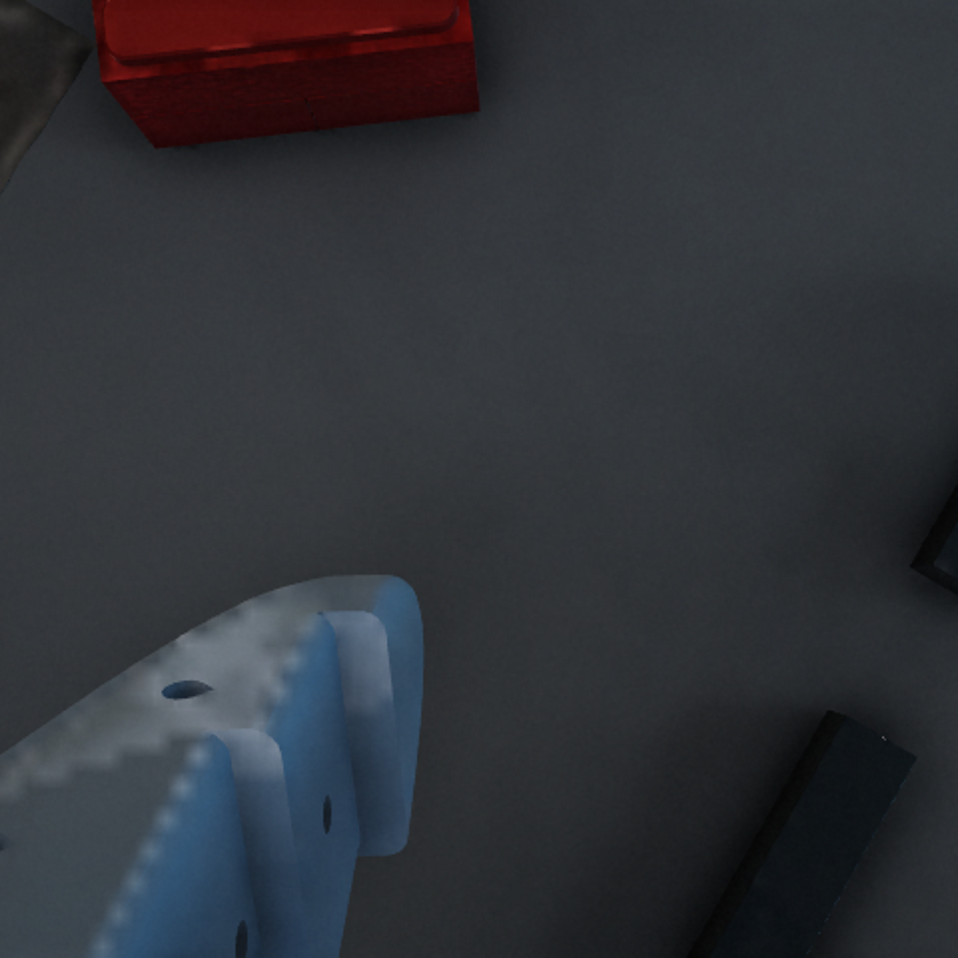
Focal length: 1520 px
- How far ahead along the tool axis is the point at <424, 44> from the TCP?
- Approximately 7.4 centimetres.
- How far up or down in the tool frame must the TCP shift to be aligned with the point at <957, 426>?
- Down 2.2 centimetres.
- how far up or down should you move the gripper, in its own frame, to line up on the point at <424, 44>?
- Up 1.6 centimetres.
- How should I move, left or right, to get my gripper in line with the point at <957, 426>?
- Right.
